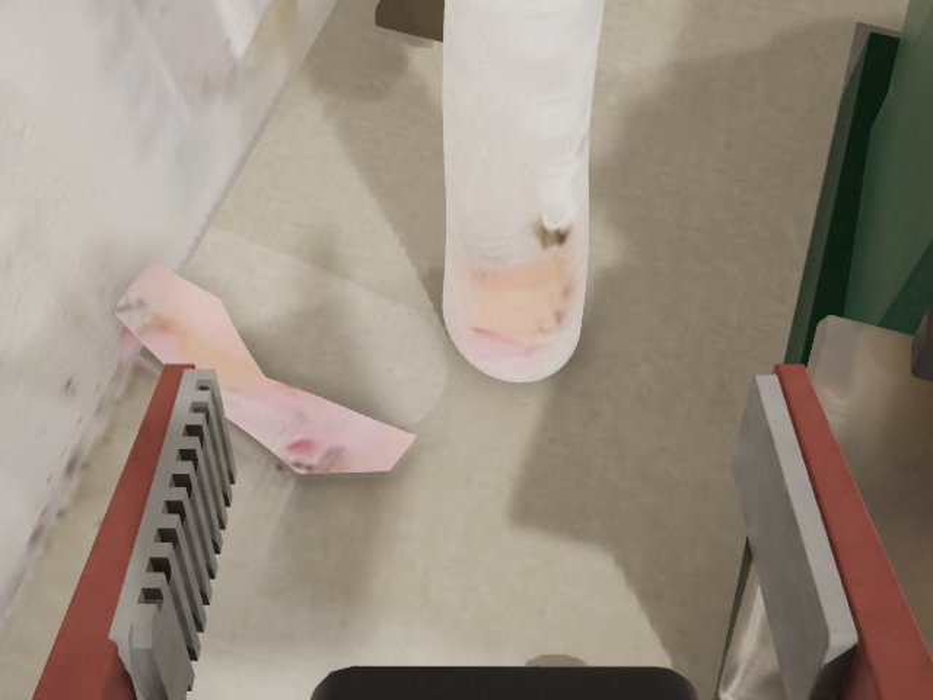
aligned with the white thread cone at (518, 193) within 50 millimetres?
No
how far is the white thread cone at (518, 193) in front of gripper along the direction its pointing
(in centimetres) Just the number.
15.5
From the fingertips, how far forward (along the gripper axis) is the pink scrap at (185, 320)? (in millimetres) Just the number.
206
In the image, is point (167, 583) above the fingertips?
No
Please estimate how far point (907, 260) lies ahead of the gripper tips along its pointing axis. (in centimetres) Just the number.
16.4
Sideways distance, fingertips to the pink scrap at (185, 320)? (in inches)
left: 4.2
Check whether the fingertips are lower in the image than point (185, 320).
Yes
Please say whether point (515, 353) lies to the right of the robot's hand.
Yes
